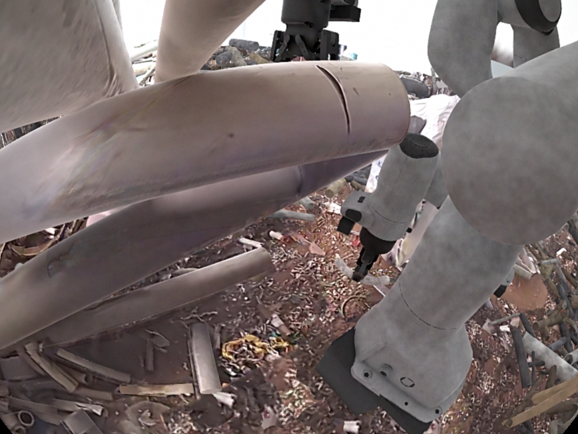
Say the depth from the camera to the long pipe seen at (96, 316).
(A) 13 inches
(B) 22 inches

(A)

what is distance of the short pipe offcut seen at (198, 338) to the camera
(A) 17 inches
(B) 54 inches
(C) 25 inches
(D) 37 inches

(A)

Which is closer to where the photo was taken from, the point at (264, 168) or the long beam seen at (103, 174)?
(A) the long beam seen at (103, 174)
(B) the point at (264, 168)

(A)

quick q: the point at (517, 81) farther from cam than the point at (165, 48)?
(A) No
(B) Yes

(A)

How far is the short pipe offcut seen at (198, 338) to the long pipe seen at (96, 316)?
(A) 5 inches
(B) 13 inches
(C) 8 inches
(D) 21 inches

(C)

